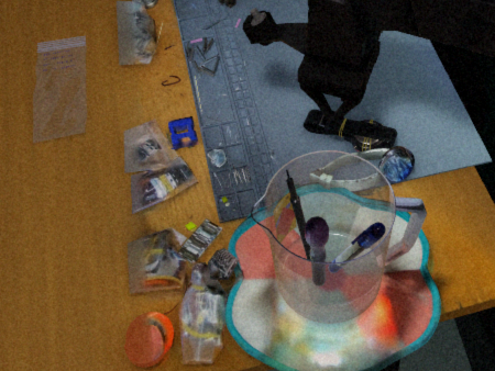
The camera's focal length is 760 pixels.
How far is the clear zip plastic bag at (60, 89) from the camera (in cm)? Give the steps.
Actual size ≈ 6.8 cm
Edge pixels: (34, 89), (85, 89)
Size in pixels = 85 - 34 = 51 px
Distance = focal length · actual size / size in pixels = 760 · 6.8 / 51 = 101.3 cm
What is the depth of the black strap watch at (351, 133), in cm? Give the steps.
Actual size ≈ 11.5 cm
Edge pixels: (303, 124), (394, 141)
Size in pixels = √((394 - 303)² + (141 - 124)²) = 93 px
Distance = focal length · actual size / size in pixels = 760 · 11.5 / 93 = 94.0 cm
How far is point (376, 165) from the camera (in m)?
0.898
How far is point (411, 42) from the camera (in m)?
1.031
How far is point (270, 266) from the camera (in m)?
0.809
